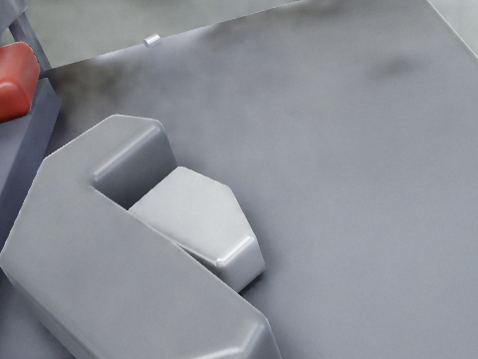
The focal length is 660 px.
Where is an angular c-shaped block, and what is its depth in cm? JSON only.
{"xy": [101, 252], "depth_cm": 14.0}
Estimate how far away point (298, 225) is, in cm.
16.5
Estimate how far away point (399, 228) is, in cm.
15.6
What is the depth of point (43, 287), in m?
0.136
